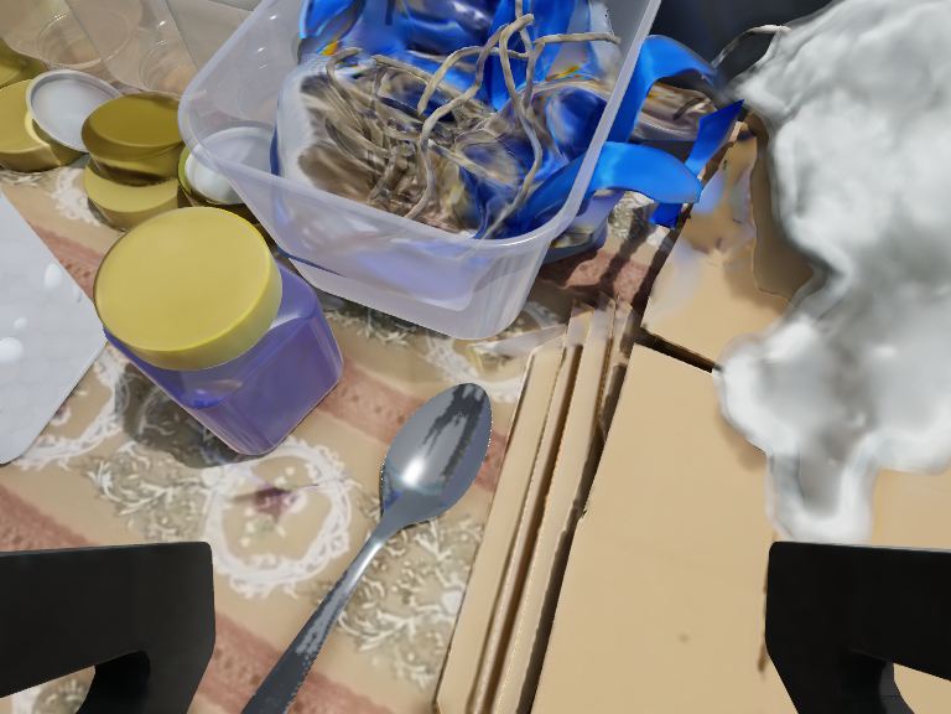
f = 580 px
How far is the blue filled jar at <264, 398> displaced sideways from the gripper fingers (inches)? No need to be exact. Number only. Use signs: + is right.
-3
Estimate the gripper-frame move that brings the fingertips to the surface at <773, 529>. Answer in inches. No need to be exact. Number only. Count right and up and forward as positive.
(+5, -2, +6)
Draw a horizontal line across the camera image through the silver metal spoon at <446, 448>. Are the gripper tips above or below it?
below
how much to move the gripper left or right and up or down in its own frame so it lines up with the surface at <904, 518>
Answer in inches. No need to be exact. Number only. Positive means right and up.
(+7, -2)
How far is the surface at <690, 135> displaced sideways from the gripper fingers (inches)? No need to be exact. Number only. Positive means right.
+5
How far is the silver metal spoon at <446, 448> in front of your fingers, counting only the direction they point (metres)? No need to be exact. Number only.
0.18
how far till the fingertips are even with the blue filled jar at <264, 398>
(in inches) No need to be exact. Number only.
6
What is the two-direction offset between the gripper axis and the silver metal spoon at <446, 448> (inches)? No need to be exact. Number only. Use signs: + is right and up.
(-1, -1)
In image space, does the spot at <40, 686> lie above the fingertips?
no
